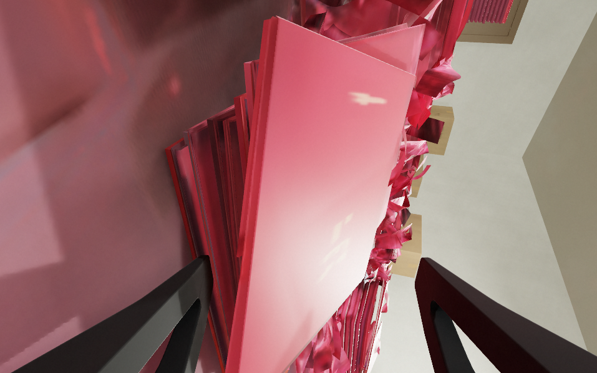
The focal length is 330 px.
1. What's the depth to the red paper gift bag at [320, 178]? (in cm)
~11.8 cm
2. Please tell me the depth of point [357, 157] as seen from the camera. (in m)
~0.144 m
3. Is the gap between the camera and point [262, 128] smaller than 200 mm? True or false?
true
